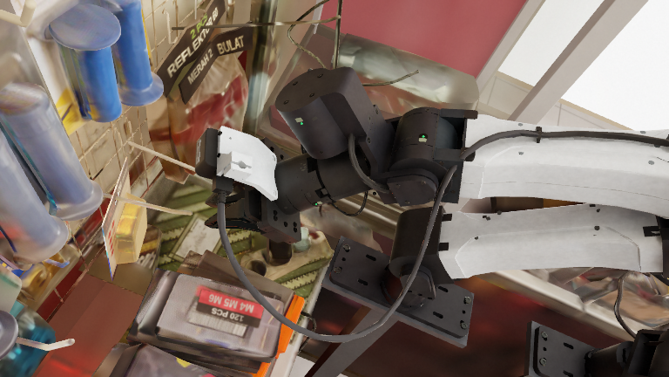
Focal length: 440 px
Input: Estimate depth: the parts box at (247, 334). (Unit: metres)
Output: 0.445
Input: Estimate depth: the wall hook at (118, 197). (Unit: metres)
Output: 0.468
Input: Estimate depth: pixel (192, 241). (Unit: metres)
Output: 0.762
Input: Estimate depth: pixel (652, 357). (Unit: metres)
Output: 0.546
Input: Estimate depth: pixel (622, 372). (Unit: metres)
Output: 0.540
Input: Estimate depth: pixel (356, 108). (Unit: metres)
Output: 0.365
